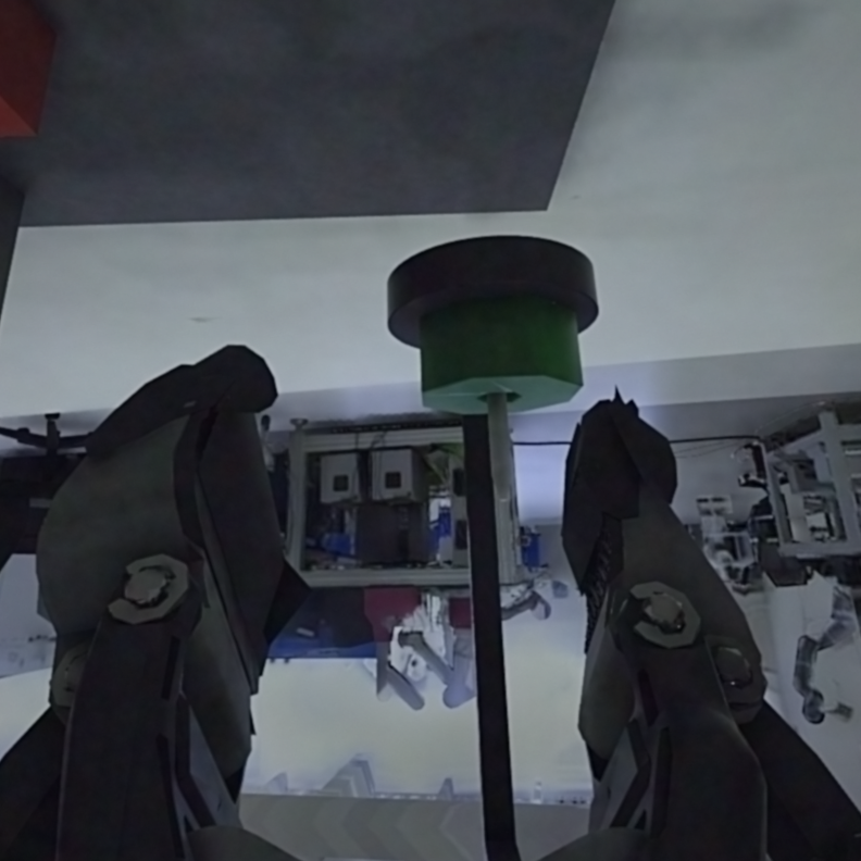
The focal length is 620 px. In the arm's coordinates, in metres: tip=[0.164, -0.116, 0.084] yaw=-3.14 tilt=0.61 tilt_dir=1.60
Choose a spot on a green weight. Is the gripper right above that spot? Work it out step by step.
Green weight: at (523, 341)
Going straight down, the gripper lands at: (414, 36)
Gap right in the image ≈ 0.024 m
Gap up in the image ≈ -0.009 m
Image right, in the arm's axes = (cos(yaw), sin(yaw)) = (cos(-3.14), sin(-3.14)) = (-1.000, -0.002)
Image up, in the arm's axes = (-sin(yaw), cos(yaw)) = (0.002, -1.000)
Move = gap right * image right + gap up * image up = 0.024 * (-1.000, -0.002) + (-0.009) * (0.002, -1.000) = (-0.024, 0.009) m
New position = tip + move = (0.164, -0.116) + (-0.024, 0.009) = (0.140, -0.107) m
Length of the move = sqrt((-0.024)^2 + 0.009^2) = 0.026 m
Lined up (within 0.02 m)? 0.026 >= 0.02, so no
